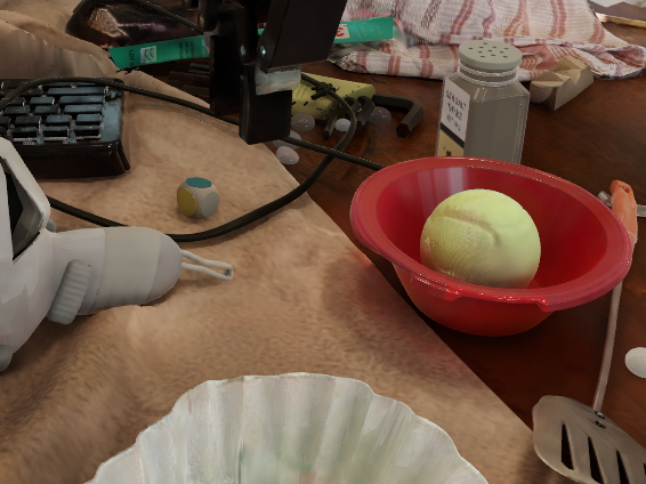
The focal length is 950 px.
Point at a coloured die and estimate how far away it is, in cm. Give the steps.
Location: (203, 198)
Edges: (177, 198), (218, 198)
Apparent size = 218 - 177 = 41 px
Real size: about 2.4 cm
Distance from the camera = focal length * real size / apparent size = 950 * 2.4 / 41 = 55.6 cm
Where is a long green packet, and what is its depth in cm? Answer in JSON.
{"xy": [187, 45], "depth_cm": 78.0}
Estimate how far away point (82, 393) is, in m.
0.406
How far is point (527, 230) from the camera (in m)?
0.488
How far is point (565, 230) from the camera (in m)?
0.536
